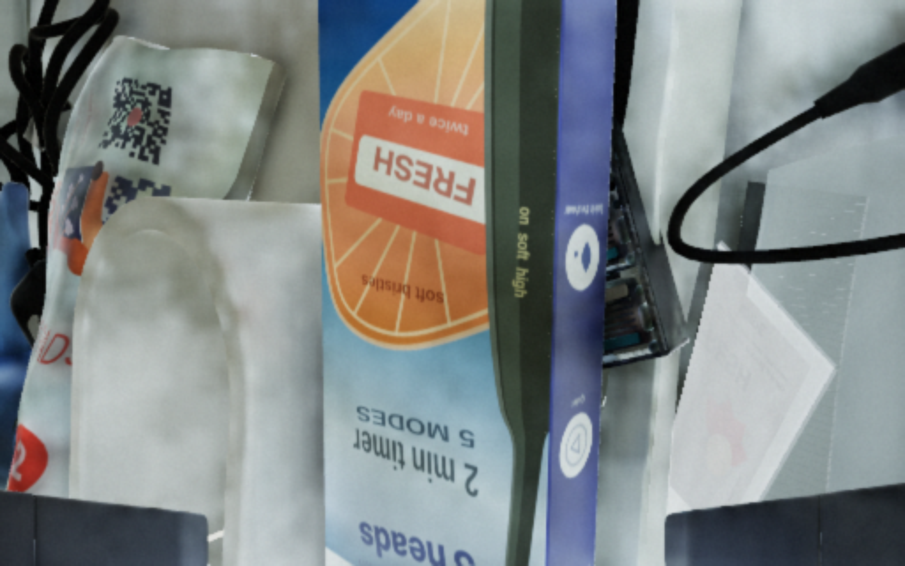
Check: point [356, 379] lies to the left of the end effector? Write 1 for yes and 0 for no. 1
Are my fingertips within 6 centimetres of point [762, 101]? Write 1 for yes and 0 for no. 0
I need to line up with point [190, 243]. How far sideways? [centimeters] Use signs: + is right. -7.8
How far forward until the jaws are level with point [356, 379]? [centimeters] 6.5
How far does point [190, 243] lie from the point of view of this shot? [centimeters] 23.3
